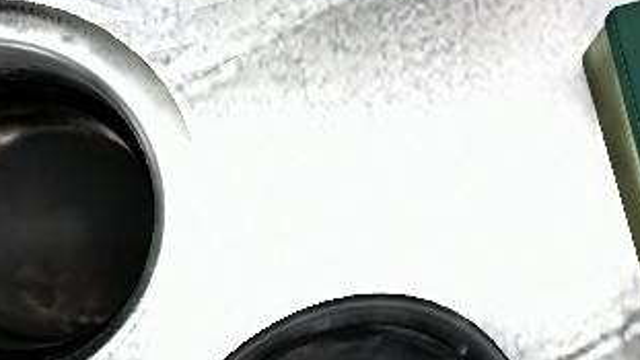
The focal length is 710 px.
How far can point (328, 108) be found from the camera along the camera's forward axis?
18.7cm

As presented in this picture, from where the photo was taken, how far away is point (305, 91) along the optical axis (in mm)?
188

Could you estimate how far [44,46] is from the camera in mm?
197

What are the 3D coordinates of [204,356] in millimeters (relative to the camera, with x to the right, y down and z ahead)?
(-29, 45, 175)

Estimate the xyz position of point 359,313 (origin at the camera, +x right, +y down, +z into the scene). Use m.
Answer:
(0.008, 0.028, 0.144)

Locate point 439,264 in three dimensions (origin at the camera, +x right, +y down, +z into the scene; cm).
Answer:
(3.0, 2.1, 17.5)

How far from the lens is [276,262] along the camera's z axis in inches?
7.05

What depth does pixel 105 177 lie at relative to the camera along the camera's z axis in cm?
24.0

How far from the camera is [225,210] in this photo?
0.18 meters

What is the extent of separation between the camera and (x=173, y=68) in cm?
19.3

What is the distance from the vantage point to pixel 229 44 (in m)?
0.19

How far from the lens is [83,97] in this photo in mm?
219
